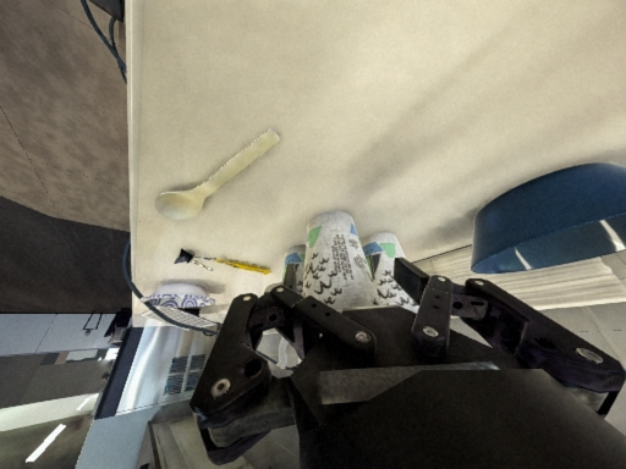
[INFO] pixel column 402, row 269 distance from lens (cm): 14
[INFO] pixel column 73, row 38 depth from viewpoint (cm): 65
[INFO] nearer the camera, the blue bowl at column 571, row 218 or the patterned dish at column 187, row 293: blue bowl
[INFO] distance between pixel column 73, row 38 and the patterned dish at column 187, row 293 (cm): 104
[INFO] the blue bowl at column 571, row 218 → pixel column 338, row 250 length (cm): 19
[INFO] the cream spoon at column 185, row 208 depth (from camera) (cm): 19
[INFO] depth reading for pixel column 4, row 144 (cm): 95
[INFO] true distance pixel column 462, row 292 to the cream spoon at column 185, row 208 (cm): 24
